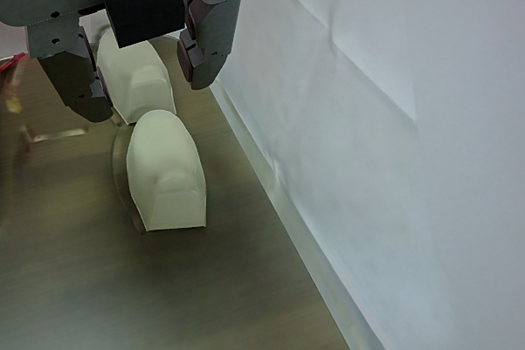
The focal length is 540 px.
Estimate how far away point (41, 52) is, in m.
0.34
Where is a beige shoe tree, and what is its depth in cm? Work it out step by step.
Position in the image: (179, 195)
Edge pixels: (127, 174), (201, 165)
Size in pixels = √((201 − 127)² + (174 − 165)²) = 75 px
Physical size ≈ 7.5 cm
Distance from the camera = focal length × physical size ÷ size in pixels = 540 × 7.5 ÷ 75 = 54.0 cm
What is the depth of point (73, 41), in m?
0.34
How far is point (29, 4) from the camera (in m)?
0.29
